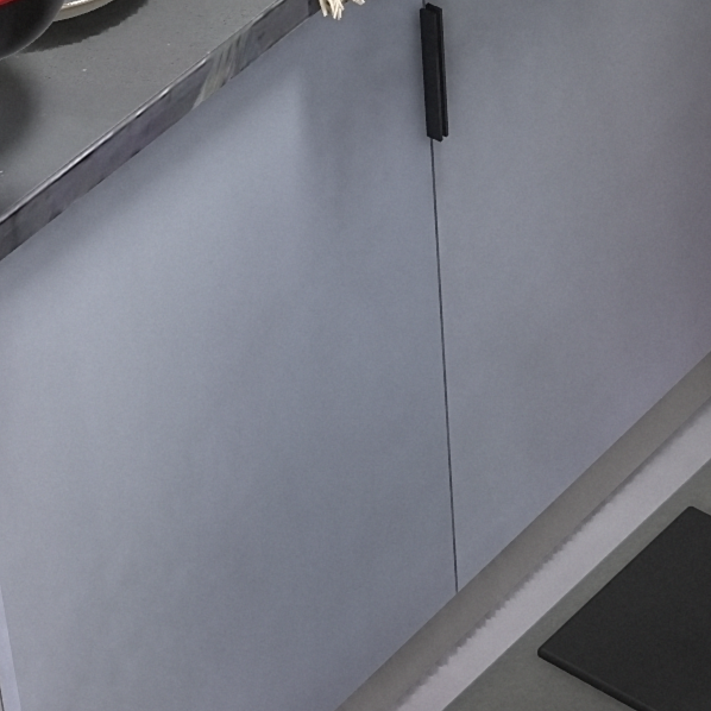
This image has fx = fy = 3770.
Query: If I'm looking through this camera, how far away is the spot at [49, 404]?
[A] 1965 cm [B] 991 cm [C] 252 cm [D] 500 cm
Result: [C] 252 cm
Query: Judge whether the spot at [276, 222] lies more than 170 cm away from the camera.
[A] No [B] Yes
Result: [B] Yes
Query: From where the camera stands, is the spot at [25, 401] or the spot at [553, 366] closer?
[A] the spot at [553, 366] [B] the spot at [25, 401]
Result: [B] the spot at [25, 401]
